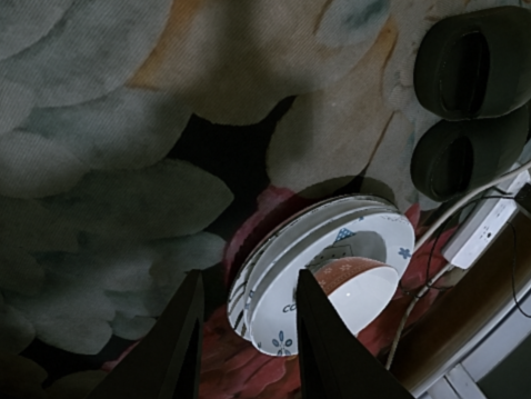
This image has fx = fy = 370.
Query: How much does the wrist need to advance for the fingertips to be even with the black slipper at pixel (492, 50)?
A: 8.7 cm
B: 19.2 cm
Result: B
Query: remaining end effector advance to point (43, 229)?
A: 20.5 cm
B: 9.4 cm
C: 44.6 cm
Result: B
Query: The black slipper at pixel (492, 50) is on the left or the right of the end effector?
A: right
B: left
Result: A
